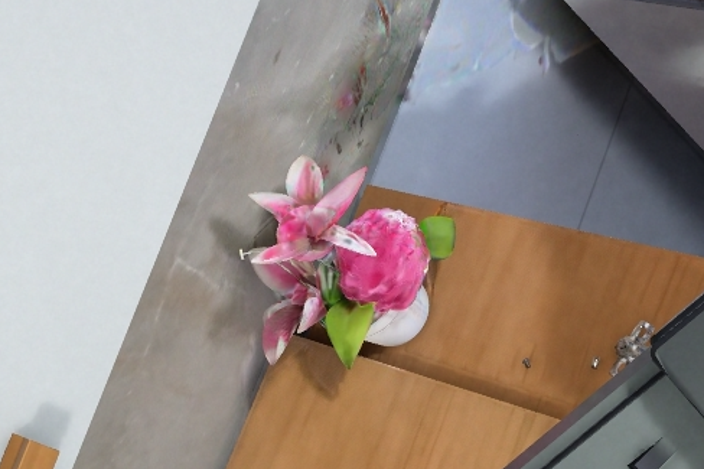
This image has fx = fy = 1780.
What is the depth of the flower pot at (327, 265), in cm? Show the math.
Real size ≈ 14.8 cm
Opposite edges: (239, 252), (424, 281)
Apparent size = √((424 − 239)² + (281 − 252)²) = 187 px
Distance from the camera = focal length × real size ÷ apparent size = 1780 × 14.8 ÷ 187 = 140.9 cm
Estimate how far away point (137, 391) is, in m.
1.423
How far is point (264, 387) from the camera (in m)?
1.522
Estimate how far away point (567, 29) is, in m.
1.812
